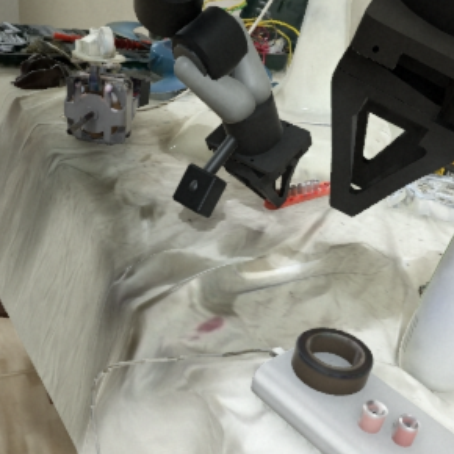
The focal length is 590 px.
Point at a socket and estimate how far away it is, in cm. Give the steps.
Location: (403, 437)
Edges: (398, 444), (413, 415)
Span in the image = √((413 - 398)² + (444 - 415)²) = 33 px
Actual span ≈ 2.0 cm
Distance from the camera = focal length × actual span / span in the image = 590 × 2.0 / 33 = 35.8 cm
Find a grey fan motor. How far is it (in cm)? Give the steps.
Location: (88, 104)
Edges: (98, 143), (114, 47)
Span in the image = √((114 - 98)² + (143 - 47)²) = 97 px
Actual span ≈ 13.2 cm
Distance from the camera = focal length × actual span / span in the image = 590 × 13.2 / 97 = 80.3 cm
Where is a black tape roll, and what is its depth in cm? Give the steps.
Location: (362, 354)
Edges: (294, 349), (369, 374)
Span in the image = √((369 - 294)² + (374 - 349)²) = 79 px
Actual span ≈ 5.2 cm
Distance from the camera = focal length × actual span / span in the image = 590 × 5.2 / 79 = 38.8 cm
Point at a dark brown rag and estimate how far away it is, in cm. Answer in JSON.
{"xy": [49, 74], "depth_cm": 98.5}
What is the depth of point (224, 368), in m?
0.430
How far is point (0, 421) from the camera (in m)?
1.559
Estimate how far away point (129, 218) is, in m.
0.622
